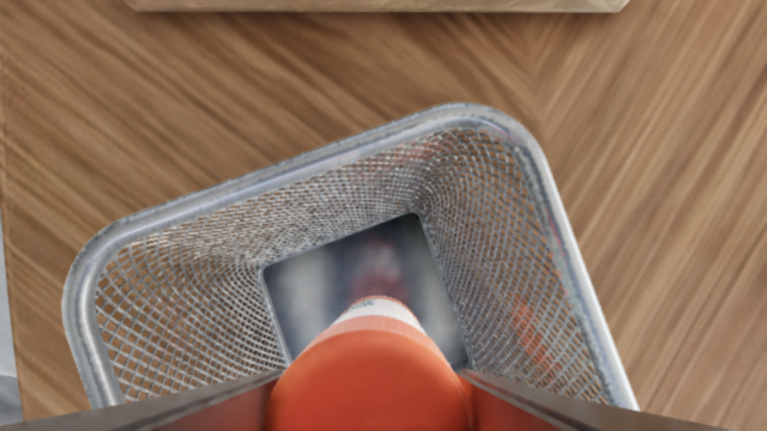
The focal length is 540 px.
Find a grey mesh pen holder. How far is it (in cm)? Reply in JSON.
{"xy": [372, 265], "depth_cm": 21.2}
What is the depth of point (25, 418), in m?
0.21
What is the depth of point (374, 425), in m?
0.07
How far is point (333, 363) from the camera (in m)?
0.07
